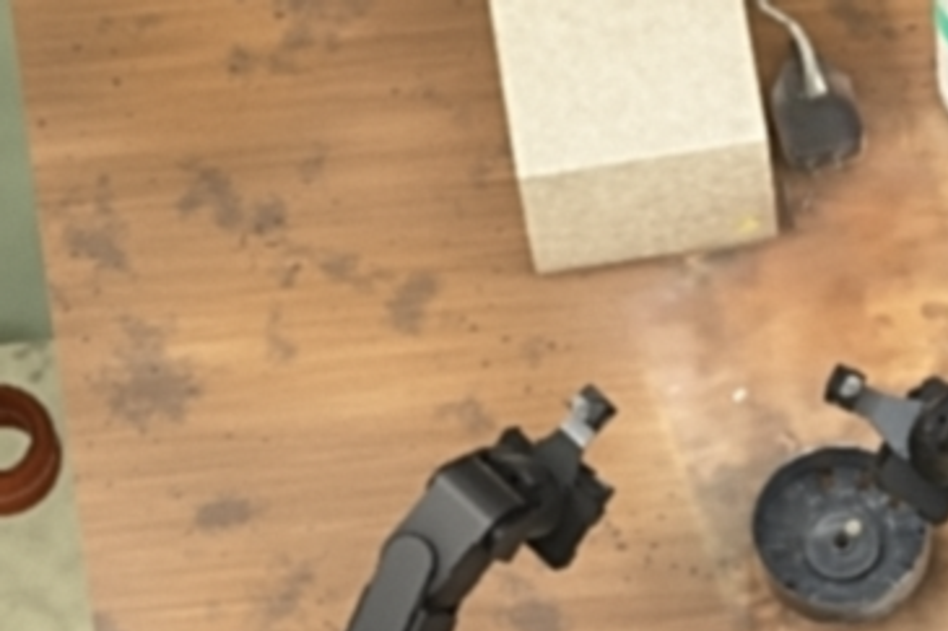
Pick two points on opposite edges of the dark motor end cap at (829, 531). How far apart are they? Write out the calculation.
True span ~ 14.7 cm
Edges: (782, 465), (887, 612)
Span in the image = sqrt((887 - 782)**2 + (612 - 465)**2) = 181 px
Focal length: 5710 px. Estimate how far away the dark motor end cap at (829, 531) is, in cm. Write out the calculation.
Depth = focal length * true span / span in the image = 5710 * 14.7 / 181 = 463.7 cm
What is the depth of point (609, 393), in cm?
463.0
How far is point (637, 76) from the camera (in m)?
4.545
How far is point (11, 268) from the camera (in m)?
5.684
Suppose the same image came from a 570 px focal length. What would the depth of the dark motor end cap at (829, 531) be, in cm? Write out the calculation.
Depth = focal length * true span / span in the image = 570 * 14.7 / 181 = 46.3 cm
